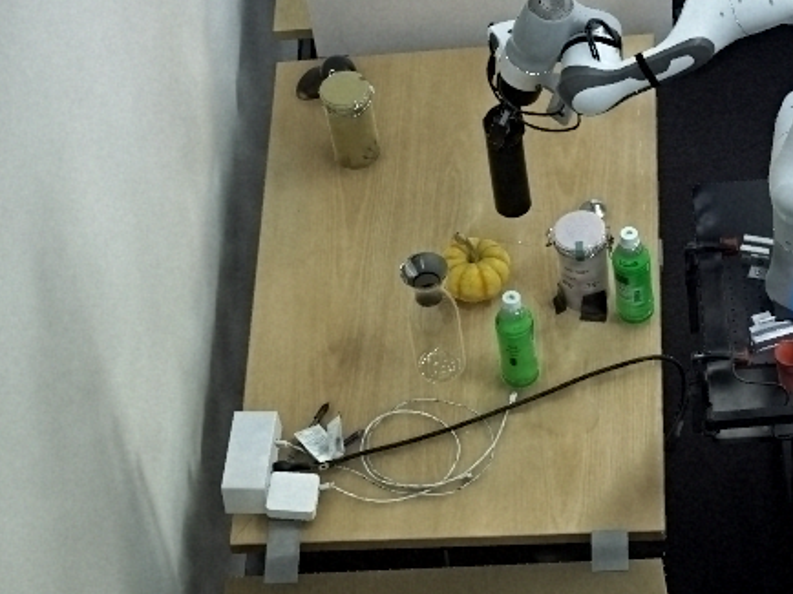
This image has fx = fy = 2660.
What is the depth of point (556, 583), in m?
4.355
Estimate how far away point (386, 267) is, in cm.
481.4
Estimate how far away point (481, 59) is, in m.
5.106
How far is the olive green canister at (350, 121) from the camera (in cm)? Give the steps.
True size ≈ 18.9 cm
Edges: (344, 71), (357, 169)
Size in the image = √((357 - 344)² + (169 - 71)²) = 99 px
Depth = focal length × true size / size in the image = 2660 × 18.9 / 99 = 507.8 cm
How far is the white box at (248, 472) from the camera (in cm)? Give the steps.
True size ≈ 18.6 cm
Edges: (242, 513), (259, 411)
Size in the image = √((259 - 242)² + (513 - 411)²) = 103 px
Depth = focal length × true size / size in the image = 2660 × 18.6 / 103 = 480.3 cm
